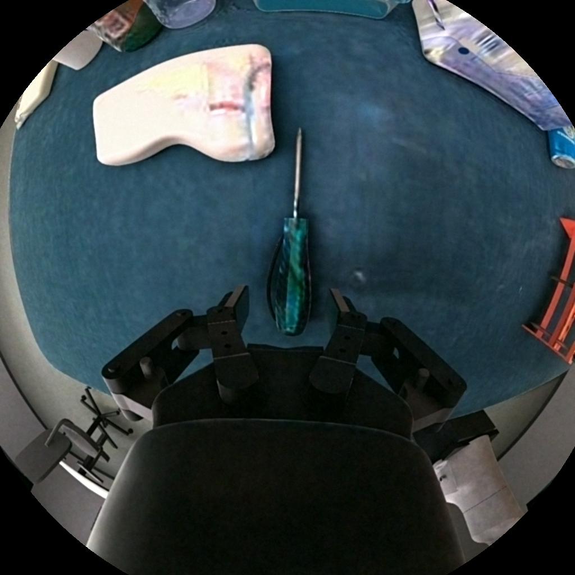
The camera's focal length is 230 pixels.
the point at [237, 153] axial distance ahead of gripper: 0.8 centimetres
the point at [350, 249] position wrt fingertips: right 4.9 centimetres, up 3.1 centimetres, forward 3.1 centimetres
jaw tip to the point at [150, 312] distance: 14.3 centimetres
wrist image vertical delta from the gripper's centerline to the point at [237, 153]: up 10.0 centimetres
